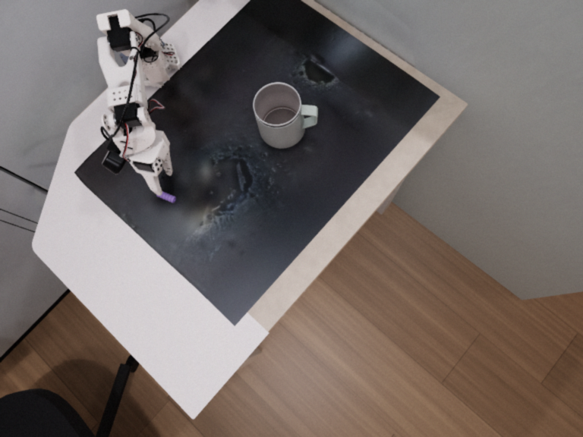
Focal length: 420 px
Give the depth of the light grey cup located at [275, 103] relative to the camera.
Answer:
About 0.82 m.
depth check: the point at [425, 139] vs the point at [38, 375], which is farther
Answer:
The point at [38, 375].
depth from camera for the point at [300, 371]
Answer:
About 1.42 m.
camera to the point at [135, 398] distance pls
Answer:
About 1.43 m.
What is the depth value of the point at [380, 432]?
Answer:
About 1.36 m.
